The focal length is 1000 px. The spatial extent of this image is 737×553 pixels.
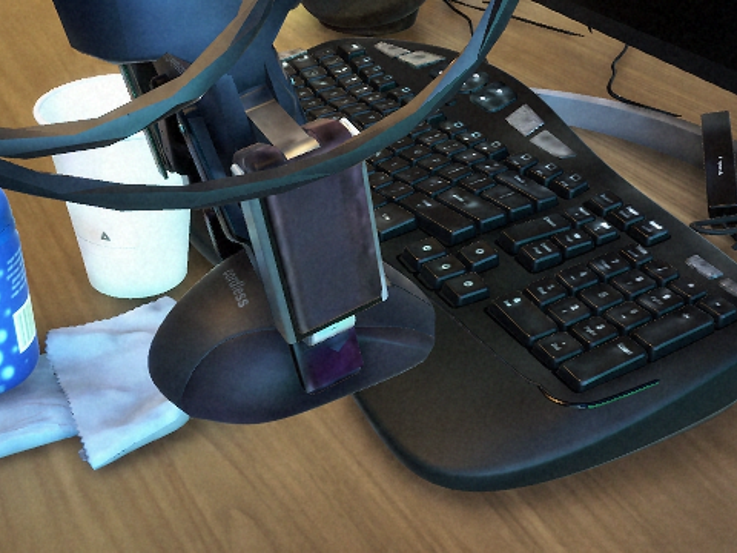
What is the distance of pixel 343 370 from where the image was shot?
1.067ft

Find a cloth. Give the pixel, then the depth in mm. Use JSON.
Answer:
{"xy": [102, 383], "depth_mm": 486}

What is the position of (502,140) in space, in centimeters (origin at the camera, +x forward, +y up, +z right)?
(64.6, 8.8, 8.6)

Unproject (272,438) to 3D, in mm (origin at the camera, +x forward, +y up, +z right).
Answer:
(468, -76, -45)

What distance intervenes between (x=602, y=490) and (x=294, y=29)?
66.0 cm

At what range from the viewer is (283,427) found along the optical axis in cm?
47.5

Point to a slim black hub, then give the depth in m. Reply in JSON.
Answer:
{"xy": [719, 169], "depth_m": 0.665}

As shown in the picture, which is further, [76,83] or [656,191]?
[656,191]

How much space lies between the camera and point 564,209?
574 mm

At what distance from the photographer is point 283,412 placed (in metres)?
0.329

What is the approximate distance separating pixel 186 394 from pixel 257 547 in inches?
4.41

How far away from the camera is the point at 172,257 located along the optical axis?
563 mm

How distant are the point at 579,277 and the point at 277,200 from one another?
0.298m

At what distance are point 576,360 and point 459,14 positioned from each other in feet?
2.139

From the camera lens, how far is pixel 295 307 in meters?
0.269

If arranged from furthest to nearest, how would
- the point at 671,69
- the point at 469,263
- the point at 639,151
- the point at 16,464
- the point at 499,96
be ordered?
the point at 671,69
the point at 639,151
the point at 499,96
the point at 469,263
the point at 16,464

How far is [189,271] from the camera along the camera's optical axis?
593mm

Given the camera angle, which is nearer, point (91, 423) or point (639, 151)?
point (91, 423)

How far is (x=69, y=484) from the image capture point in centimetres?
43.7
